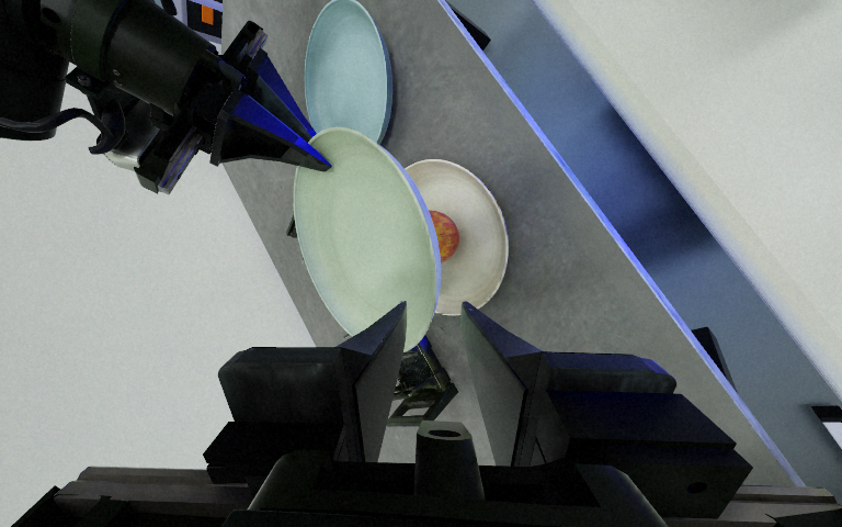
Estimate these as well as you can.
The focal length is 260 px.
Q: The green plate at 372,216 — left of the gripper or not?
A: Yes
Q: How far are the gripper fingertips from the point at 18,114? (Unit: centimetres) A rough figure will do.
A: Estimated at 27 cm.
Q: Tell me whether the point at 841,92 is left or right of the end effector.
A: That's right.
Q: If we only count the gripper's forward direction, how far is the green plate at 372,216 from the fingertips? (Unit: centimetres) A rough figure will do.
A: 10 cm ahead.
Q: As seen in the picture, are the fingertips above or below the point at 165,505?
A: In the picture, the fingertips are above the point at 165,505.
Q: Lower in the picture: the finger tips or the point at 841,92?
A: In the picture, the finger tips appear lower than the point at 841,92.
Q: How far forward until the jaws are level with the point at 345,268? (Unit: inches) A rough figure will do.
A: I'd say 5 in.
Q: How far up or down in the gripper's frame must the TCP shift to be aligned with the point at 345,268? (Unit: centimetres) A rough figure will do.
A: Move 3 cm down.
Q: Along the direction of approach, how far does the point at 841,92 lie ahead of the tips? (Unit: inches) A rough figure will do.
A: Close to 2 in.
